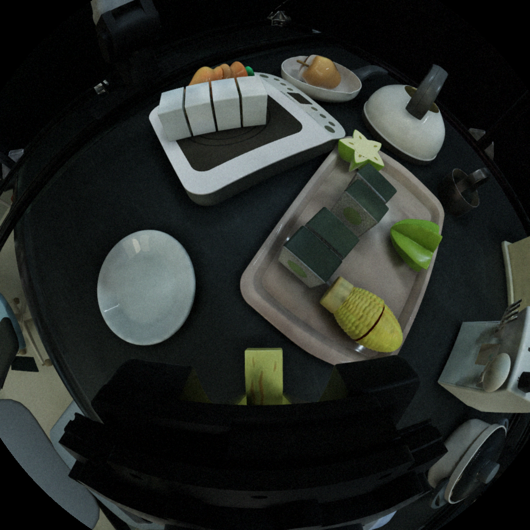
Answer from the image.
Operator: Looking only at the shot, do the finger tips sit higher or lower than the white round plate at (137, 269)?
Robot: lower
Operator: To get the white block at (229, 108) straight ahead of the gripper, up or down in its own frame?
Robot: up
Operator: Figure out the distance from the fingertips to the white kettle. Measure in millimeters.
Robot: 316
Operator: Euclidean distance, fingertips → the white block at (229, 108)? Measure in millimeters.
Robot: 226
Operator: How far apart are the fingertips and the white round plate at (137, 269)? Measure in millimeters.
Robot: 149
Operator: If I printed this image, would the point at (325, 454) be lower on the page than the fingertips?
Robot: yes
